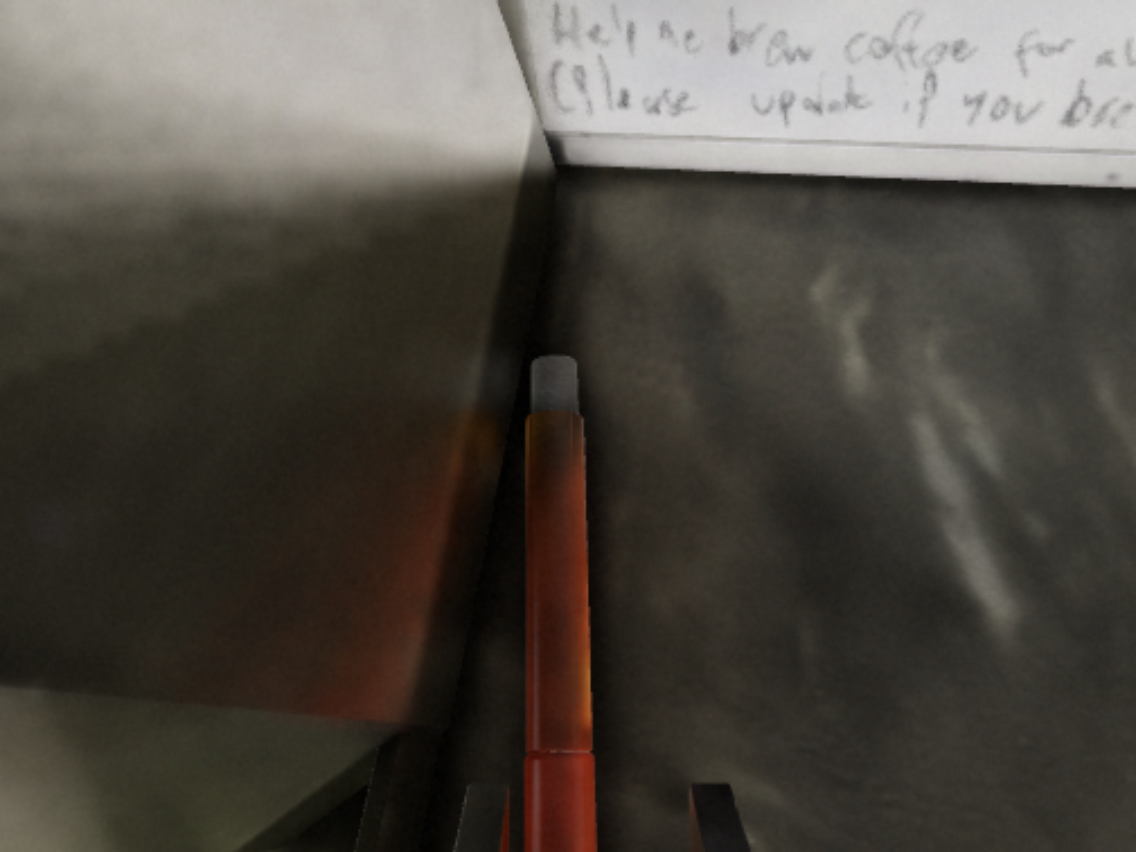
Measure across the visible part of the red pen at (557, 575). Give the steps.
Real size ≈ 10.9 cm
Edge pixels: (555, 354), (560, 750)
Size in the image = √((560 - 555)² + (750 - 354)²) = 396 px
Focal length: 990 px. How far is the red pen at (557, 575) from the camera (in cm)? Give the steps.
Distance = focal length · real size / size in the image = 990 · 10.9 / 396 = 27.2 cm
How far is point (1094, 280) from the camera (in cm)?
29.6
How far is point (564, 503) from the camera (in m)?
0.277
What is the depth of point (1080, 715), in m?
0.249
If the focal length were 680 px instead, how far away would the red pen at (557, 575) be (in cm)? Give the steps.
Distance = focal length · real size / size in the image = 680 · 10.9 / 396 = 18.7 cm
